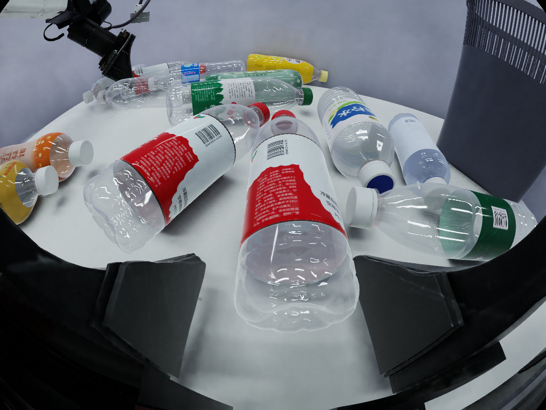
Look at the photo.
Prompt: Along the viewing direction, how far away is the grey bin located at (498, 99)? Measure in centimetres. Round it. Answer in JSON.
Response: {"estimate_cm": 18}

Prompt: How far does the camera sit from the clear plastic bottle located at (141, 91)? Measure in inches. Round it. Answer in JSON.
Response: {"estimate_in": 13}

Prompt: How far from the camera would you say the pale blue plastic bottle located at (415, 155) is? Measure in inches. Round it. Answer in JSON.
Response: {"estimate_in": 8}

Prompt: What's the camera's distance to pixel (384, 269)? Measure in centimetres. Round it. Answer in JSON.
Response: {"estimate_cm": 9}

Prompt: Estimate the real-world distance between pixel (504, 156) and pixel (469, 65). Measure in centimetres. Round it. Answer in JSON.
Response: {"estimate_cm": 14}

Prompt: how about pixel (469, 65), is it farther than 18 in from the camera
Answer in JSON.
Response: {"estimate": false}

